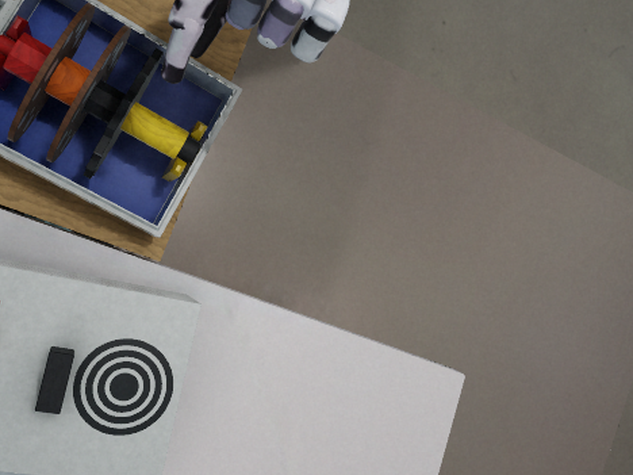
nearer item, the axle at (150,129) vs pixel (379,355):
axle at (150,129)
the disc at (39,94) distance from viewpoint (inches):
20
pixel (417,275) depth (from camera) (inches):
59
